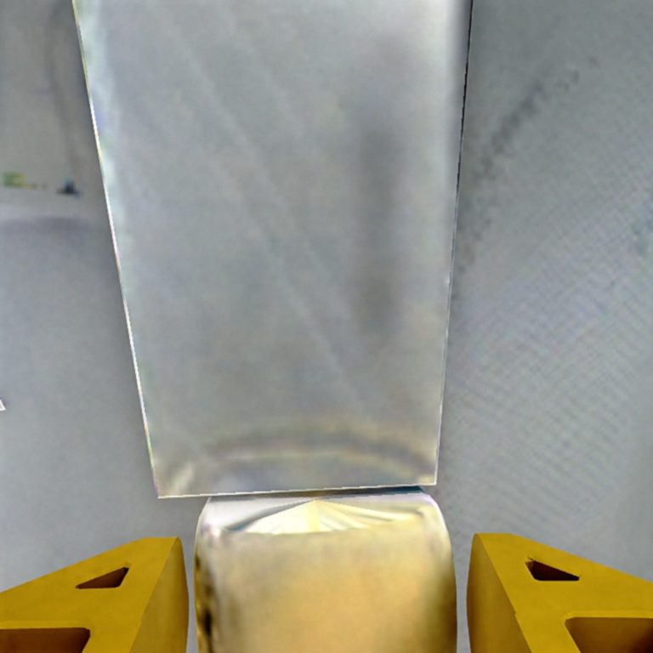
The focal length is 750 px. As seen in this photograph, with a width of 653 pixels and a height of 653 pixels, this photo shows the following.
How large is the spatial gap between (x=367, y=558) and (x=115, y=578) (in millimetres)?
28

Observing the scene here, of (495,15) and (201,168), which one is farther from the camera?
(495,15)

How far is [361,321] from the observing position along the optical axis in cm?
9.0

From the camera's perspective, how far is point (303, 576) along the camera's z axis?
8.6cm

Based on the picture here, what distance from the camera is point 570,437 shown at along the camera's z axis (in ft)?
0.492

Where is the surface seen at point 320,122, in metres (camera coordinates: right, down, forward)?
(-0.001, -0.023, 0.086)

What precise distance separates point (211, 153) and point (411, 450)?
4.3cm

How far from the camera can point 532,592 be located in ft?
0.247

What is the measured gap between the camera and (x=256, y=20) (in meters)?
0.083

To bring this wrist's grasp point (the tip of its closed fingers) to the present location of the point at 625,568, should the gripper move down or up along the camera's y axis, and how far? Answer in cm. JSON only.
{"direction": "down", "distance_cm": 2.2}

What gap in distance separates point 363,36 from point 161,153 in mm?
26

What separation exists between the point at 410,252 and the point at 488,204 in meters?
0.055

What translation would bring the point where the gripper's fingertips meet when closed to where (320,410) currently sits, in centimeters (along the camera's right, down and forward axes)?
(-0.1, -1.9, -0.3)

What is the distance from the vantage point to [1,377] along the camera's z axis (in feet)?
0.454

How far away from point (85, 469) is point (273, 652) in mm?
70

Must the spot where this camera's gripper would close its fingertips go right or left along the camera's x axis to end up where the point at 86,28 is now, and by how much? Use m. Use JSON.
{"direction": "left", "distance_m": 0.026}

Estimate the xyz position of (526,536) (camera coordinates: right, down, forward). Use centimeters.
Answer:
(4.1, 4.3, 15.4)

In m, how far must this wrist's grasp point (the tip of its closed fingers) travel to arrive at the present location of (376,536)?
0.011

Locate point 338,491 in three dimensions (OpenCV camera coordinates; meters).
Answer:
(0.002, 0.021, 0.095)

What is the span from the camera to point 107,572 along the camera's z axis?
0.081m

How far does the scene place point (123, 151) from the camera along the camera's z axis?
8.4cm

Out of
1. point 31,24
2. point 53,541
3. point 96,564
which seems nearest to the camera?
point 96,564

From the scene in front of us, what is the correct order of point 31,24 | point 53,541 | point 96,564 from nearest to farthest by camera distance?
point 96,564, point 31,24, point 53,541

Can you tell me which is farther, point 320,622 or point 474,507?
point 474,507

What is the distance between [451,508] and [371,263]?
3.12 inches

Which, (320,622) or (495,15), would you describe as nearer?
(320,622)

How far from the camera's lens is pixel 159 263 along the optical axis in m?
0.087
